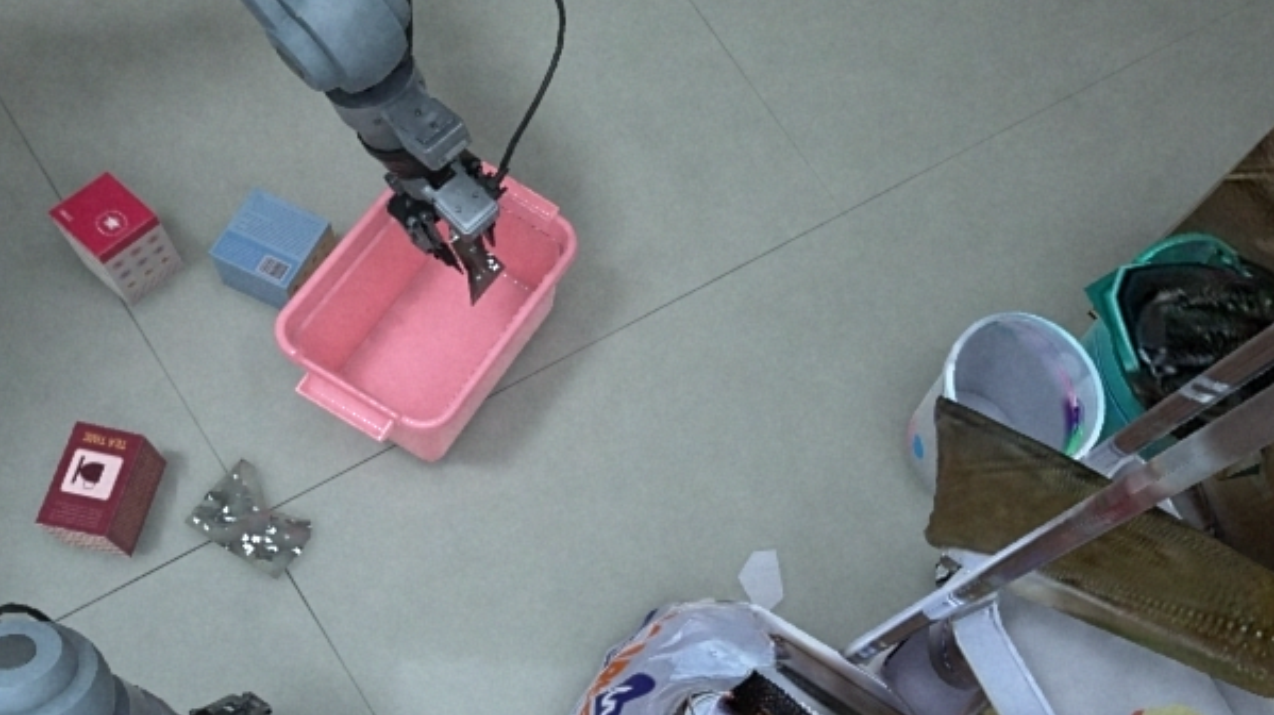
The actual distance between the red star-patterned box near 128,233 and the dark red box near 101,496 is close to 26.2 centimetres.
The red star-patterned box near 128,233 has a width of 12.3 centimetres.
Looking through the camera, the foil bag near 271,552 is about 114.9 centimetres away.
The physical width of the dark red box near 101,496 comes out to 9.2 centimetres.
